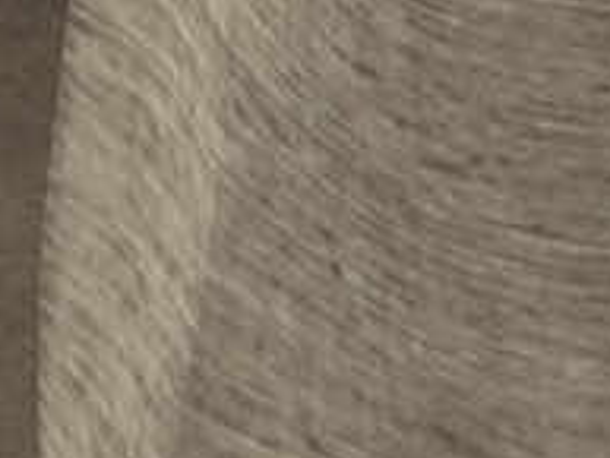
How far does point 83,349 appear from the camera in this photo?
26.2 centimetres

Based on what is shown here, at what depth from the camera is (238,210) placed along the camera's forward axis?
30.7 centimetres

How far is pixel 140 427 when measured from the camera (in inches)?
10.77

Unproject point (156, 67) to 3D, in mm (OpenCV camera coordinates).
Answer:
(-18, -19, 290)

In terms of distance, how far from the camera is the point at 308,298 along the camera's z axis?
31.1cm

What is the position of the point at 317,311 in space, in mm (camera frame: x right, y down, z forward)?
(2, 11, 312)

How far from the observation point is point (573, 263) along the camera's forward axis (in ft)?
1.160

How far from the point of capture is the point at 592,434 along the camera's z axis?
0.336m

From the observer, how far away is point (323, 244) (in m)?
0.320

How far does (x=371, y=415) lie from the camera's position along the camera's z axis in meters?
0.311

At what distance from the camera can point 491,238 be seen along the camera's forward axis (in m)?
0.350

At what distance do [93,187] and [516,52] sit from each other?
11.8 cm

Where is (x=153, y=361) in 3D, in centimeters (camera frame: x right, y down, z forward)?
(-1.7, 1.5, 27.8)

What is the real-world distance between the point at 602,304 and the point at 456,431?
4.0cm
